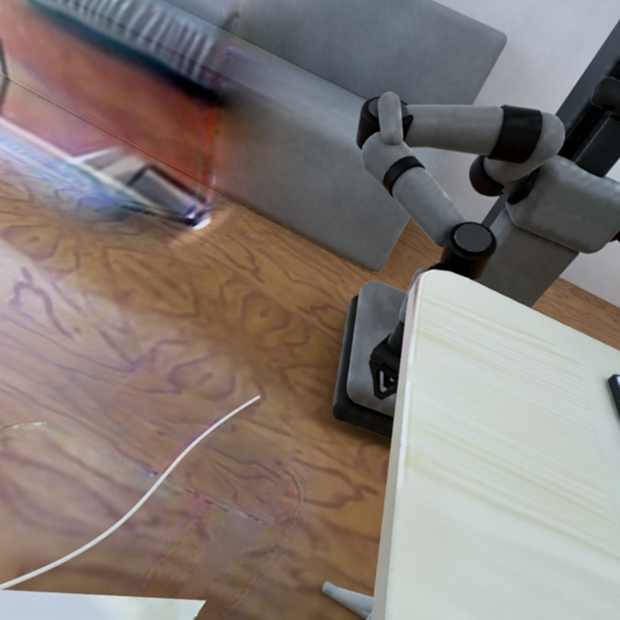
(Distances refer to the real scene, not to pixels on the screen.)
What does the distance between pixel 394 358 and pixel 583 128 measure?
64.8 centimetres

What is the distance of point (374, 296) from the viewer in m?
1.277

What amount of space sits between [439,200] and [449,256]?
0.280ft

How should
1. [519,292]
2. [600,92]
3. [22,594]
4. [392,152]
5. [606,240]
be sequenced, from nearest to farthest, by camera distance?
[22,594]
[392,152]
[600,92]
[606,240]
[519,292]

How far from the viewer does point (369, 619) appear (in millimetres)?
526

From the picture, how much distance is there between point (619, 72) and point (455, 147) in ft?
1.179

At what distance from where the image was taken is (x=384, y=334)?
1.158 meters

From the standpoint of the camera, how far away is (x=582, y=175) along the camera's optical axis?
788 millimetres

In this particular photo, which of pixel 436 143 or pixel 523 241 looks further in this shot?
pixel 523 241

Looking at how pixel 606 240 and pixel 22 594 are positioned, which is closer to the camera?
pixel 22 594

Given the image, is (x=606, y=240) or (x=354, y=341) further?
(x=354, y=341)

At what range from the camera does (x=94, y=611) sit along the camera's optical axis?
0.245 metres

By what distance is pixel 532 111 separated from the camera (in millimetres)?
709

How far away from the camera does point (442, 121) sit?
71.0 cm

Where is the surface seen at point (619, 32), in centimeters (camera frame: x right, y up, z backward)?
(58.1, 52.1, -81.3)

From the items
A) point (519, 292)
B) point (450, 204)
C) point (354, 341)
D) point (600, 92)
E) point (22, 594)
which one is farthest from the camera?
point (354, 341)

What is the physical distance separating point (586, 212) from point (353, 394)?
1.986 feet

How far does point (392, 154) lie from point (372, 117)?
93mm

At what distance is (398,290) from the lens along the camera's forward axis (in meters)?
1.346

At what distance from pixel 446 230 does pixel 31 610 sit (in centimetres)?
56.1

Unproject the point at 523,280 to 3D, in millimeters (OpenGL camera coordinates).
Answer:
(468, 64, -948)

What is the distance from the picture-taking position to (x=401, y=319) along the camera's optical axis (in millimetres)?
601

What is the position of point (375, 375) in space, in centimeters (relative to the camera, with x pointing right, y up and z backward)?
(9.8, -9.8, -65.1)
